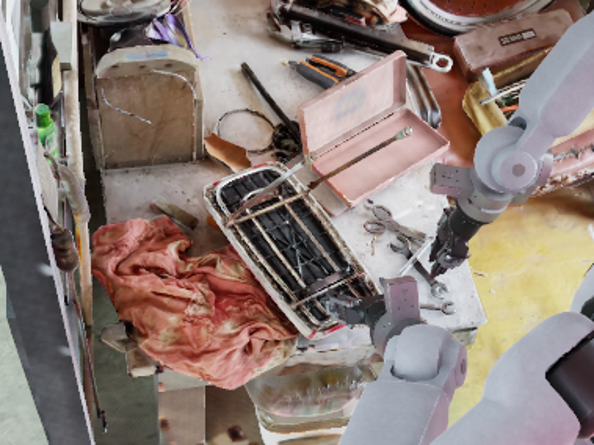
At what distance from the camera does the long black bar at x=304, y=16 appear?
231 cm
Is the metal bike rack at x=303, y=260 out past 120 cm from the camera?
yes
What is the distance between the camera and the surface at x=16, y=162?
129 cm
